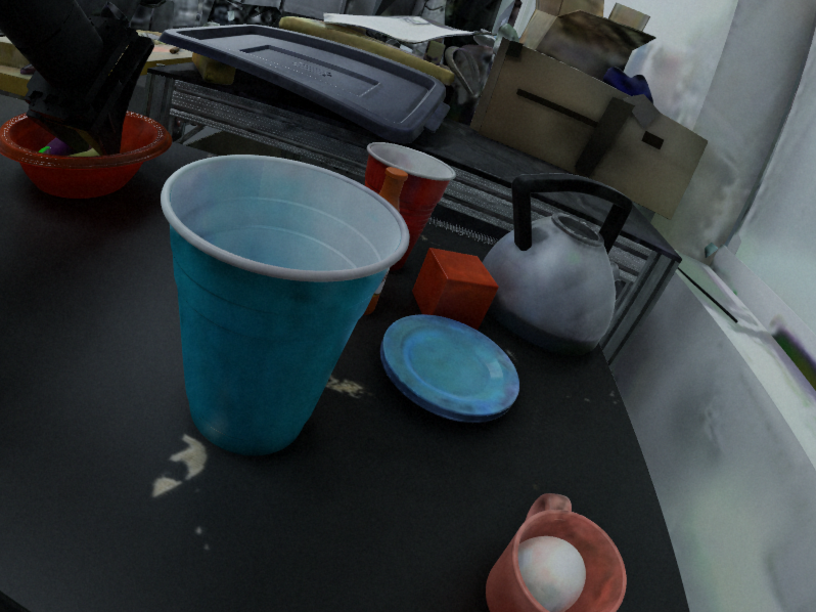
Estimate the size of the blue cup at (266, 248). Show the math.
Physical span ≈ 12.1 cm
Edges: (185, 388), (315, 165)
Apparent span = sqrt((315 - 185)^2 + (388 - 165)^2) = 258 px
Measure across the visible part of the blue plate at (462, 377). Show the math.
Physical span ≈ 9.7 cm
Edges: (385, 332), (516, 398)
Apparent span = sqrt((516 - 385)^2 + (398 - 332)^2) = 147 px
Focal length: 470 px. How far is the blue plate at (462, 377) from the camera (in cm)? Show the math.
Depth = focal length * physical span / apparent span = 470 * 9.7 / 147 = 31.0 cm
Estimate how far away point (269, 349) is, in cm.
16.4
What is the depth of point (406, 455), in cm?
23.9
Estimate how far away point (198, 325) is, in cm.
16.7
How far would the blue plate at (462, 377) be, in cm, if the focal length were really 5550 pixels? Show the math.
Depth = focal length * physical span / apparent span = 5550 * 9.7 / 147 = 366.2 cm
